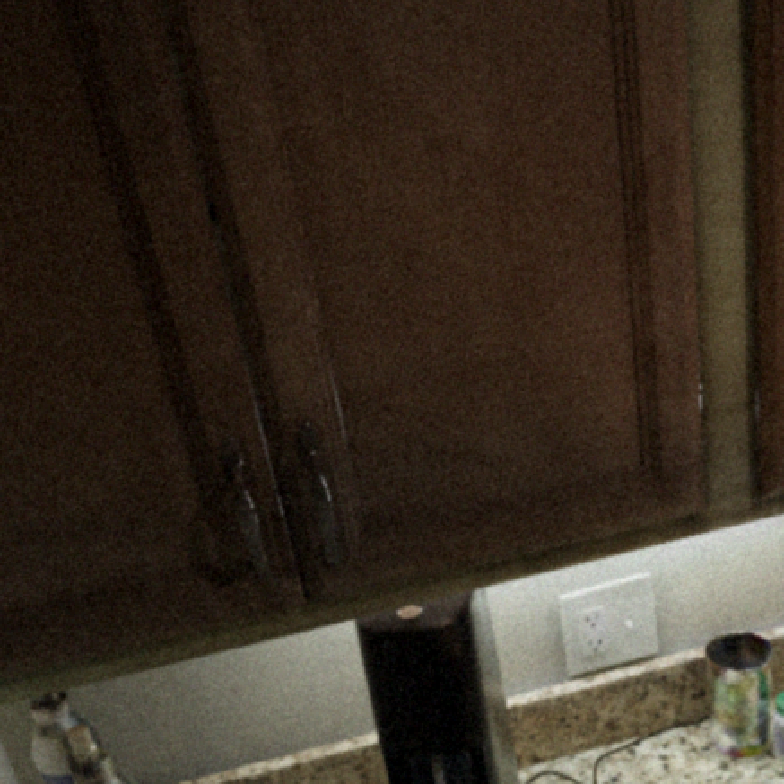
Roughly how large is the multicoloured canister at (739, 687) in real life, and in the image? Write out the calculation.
Actual span ≈ 15.8 cm
Opposite edges: (739, 631), (739, 757)
Span in the image = 757 - 631 = 126 px
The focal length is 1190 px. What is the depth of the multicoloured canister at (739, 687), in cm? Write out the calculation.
Distance = focal length * actual span / span in the image = 1190 * 15.8 / 126 = 149.2 cm
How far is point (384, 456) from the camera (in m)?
0.949
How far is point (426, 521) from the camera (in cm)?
98.4
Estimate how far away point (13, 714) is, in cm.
132.4
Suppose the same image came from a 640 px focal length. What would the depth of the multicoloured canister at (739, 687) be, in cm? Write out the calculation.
Distance = focal length * actual span / span in the image = 640 * 15.8 / 126 = 80.3 cm
